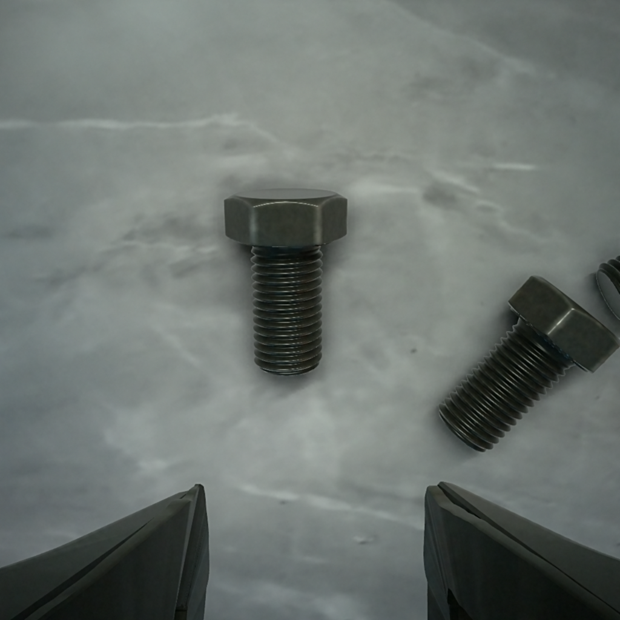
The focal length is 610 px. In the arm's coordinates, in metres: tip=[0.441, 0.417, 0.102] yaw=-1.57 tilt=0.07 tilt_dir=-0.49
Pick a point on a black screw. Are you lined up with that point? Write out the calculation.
Black screw: at (277, 213)
Going straight down, the gripper lands at: (303, 384)
Offset right in the image ≈ -0.005 m
Offset up in the image ≈ 0.043 m
Image right, in the arm's axes = (cos(yaw), sin(yaw)) = (cos(-1.57), sin(-1.57)) = (0.001, -1.000)
Image up, in the arm's axes = (-sin(yaw), cos(yaw)) = (1.000, 0.001)
Move = offset right * image right + offset up * image up = -0.005 * (0.001, -1.000) + 0.043 * (1.000, 0.001) = (0.043, 0.005) m
Goal = tip + move = (0.441, 0.417) + (0.043, 0.005) = (0.484, 0.422) m
Length of the move = sqrt(0.043^2 + 0.005^2) = 0.043 m
Lined up (within 0.02 m)? 0.043 >= 0.02, so no
